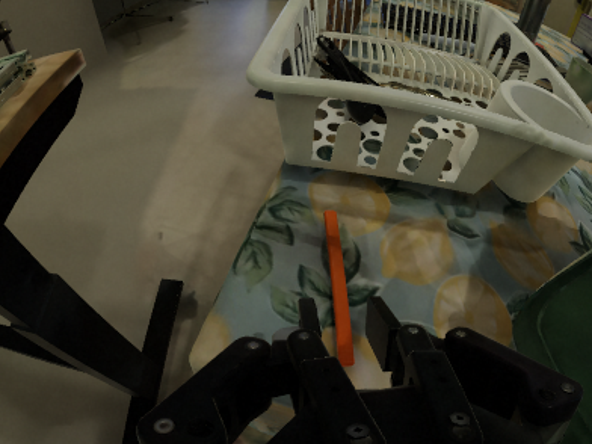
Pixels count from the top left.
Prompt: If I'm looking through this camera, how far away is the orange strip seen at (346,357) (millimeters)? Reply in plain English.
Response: The orange strip seen at (346,357) lies at roughly 222 millimetres from the camera.

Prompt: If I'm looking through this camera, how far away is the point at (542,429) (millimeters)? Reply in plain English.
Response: The point at (542,429) lies at roughly 72 millimetres from the camera.

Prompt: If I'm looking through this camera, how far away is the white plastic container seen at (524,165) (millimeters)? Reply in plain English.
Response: The white plastic container seen at (524,165) lies at roughly 283 millimetres from the camera.

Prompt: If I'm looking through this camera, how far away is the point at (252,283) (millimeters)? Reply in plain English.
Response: The point at (252,283) lies at roughly 266 millimetres from the camera.

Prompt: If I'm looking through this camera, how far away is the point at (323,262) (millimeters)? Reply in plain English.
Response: The point at (323,262) lies at roughly 280 millimetres from the camera.

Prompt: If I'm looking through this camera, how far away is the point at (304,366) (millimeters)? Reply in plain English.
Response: The point at (304,366) lies at roughly 95 millimetres from the camera.

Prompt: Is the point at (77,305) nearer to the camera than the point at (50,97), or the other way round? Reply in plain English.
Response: Of the point at (50,97) and the point at (77,305), the shallower in depth is the point at (50,97).

